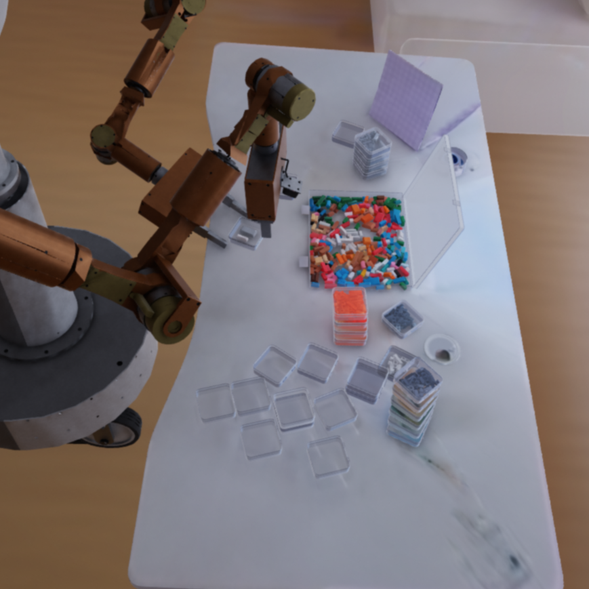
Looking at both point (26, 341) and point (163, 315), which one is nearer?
point (163, 315)

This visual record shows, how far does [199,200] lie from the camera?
3.431 ft

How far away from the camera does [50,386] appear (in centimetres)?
164.2

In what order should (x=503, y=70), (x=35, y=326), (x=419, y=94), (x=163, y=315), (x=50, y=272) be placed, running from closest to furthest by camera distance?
(x=50, y=272)
(x=163, y=315)
(x=419, y=94)
(x=35, y=326)
(x=503, y=70)

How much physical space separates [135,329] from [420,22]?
4.611ft

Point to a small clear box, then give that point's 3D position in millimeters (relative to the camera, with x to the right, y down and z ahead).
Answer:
(400, 320), at (180, 45, 1280)

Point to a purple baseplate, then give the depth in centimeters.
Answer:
[401, 93], 153.4 centimeters

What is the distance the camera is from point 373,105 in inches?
62.93

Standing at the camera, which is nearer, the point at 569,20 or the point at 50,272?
the point at 50,272

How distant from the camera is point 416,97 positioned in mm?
1509

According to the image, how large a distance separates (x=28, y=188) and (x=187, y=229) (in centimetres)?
48.6

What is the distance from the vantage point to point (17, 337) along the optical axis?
5.459ft

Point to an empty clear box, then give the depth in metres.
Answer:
[361,376], 1.192 metres

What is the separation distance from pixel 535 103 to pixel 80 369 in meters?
1.73

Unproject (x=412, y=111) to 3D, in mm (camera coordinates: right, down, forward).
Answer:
(239, -371, 1528)

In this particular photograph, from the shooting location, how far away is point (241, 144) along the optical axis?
1.05 metres

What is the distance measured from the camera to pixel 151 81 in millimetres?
1423

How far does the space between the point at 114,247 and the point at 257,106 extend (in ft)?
3.08

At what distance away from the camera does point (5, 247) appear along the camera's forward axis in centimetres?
87.3

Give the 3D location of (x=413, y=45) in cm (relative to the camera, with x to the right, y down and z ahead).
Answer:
(38.1, -80.0, 242.5)
